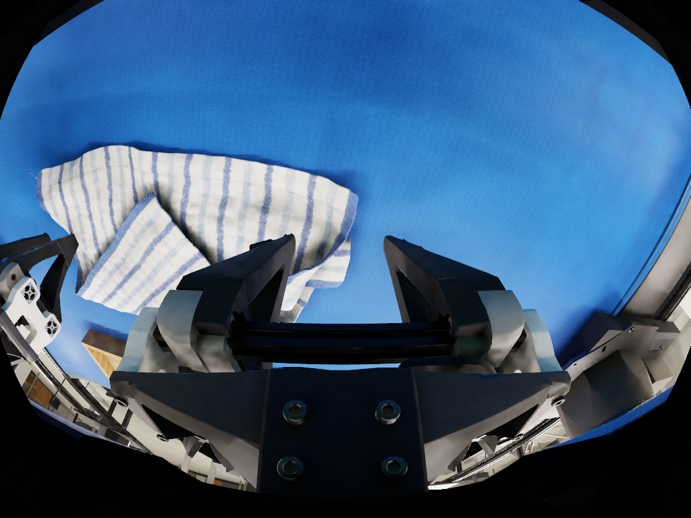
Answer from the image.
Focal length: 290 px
Between the point at (569, 251) and the wooden tray wall at (109, 349), the more distant from the lens is the wooden tray wall at (109, 349).
From where the picture was taken, the point at (241, 266) is about 11 centimetres away.
The point at (487, 352) sits 8 centimetres from the camera.
In the real scene, the wooden tray wall at (109, 349) and the point at (411, 79) are separated by 42 centimetres, point to point.
From the lens, the point at (411, 79) is about 14 centimetres away.
